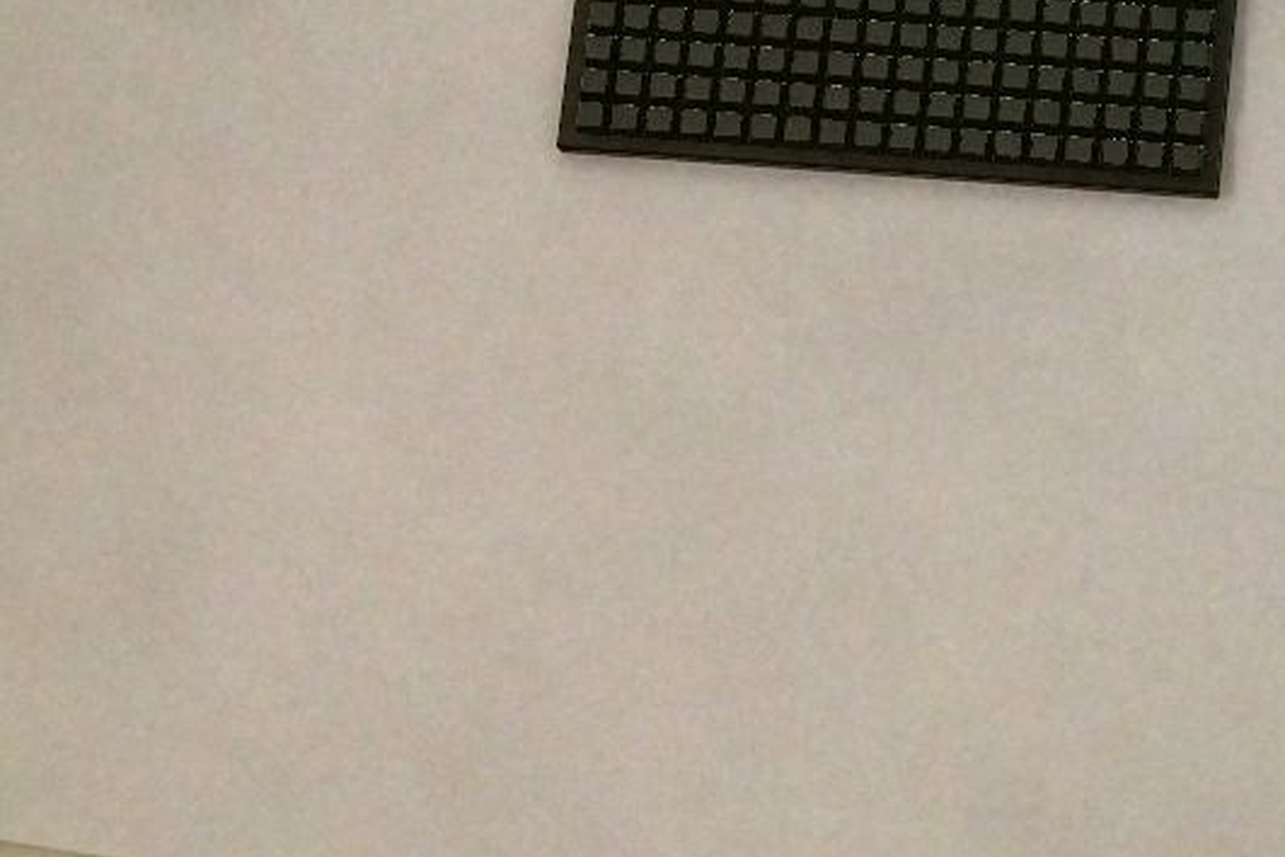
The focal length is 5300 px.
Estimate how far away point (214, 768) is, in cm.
281.9
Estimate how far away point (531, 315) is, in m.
2.861
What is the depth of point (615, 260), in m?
2.864
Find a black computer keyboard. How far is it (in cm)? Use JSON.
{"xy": [1087, 25], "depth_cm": 284.7}
